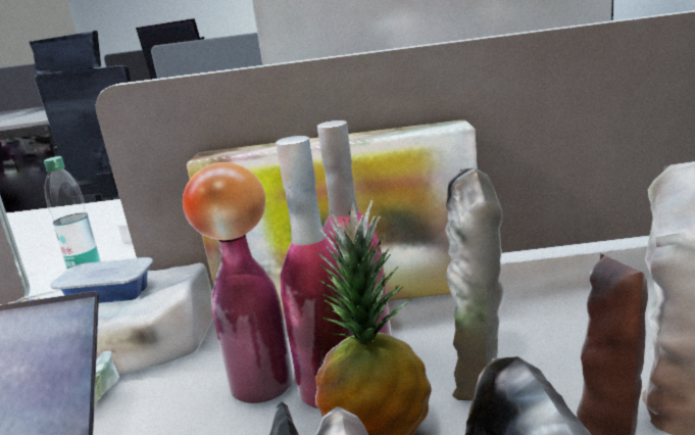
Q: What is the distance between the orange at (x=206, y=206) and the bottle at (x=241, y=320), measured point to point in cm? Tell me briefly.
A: Close to 12.9 cm.
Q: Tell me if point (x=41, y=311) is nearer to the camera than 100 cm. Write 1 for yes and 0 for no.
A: 1
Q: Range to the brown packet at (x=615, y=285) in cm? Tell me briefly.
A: Roughly 46.0 cm.
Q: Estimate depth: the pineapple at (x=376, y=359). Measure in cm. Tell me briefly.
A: 52.9 cm.
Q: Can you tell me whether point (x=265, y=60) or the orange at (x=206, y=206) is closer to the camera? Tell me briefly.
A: The orange at (x=206, y=206) is closer.
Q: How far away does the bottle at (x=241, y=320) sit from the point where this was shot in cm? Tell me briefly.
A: Roughly 62.8 cm from the viewpoint.
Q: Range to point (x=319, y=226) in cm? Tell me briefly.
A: I'd say 60.0 cm.
